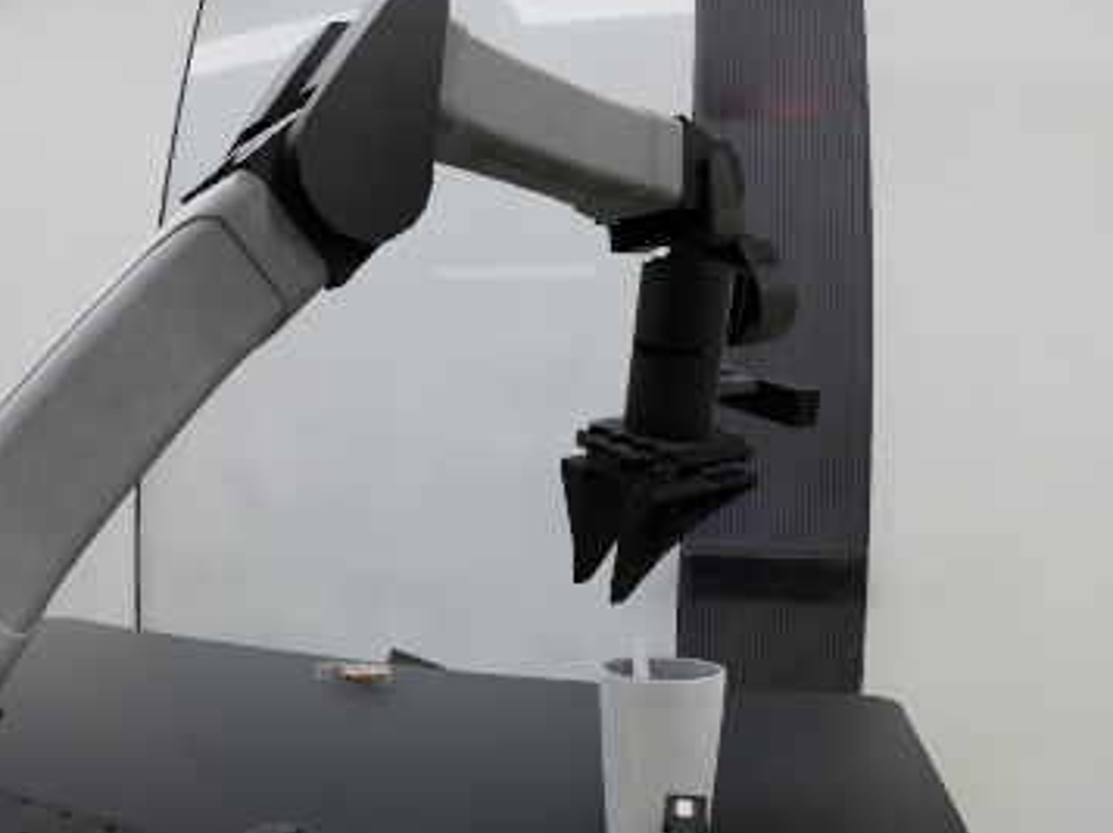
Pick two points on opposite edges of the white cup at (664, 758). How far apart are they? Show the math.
Actual size ~ 7.6 cm
Opposite edges: (601, 758), (717, 758)
Apparent size = 717 - 601 = 116 px
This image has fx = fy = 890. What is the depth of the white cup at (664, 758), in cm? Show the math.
Distance = focal length * actual size / apparent size = 890 * 7.6 / 116 = 58.3 cm
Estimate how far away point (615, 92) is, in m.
1.536
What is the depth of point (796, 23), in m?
1.483
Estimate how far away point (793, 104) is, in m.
1.480
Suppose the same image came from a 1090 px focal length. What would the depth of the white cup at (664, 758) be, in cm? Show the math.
Distance = focal length * actual size / apparent size = 1090 * 7.6 / 116 = 71.4 cm
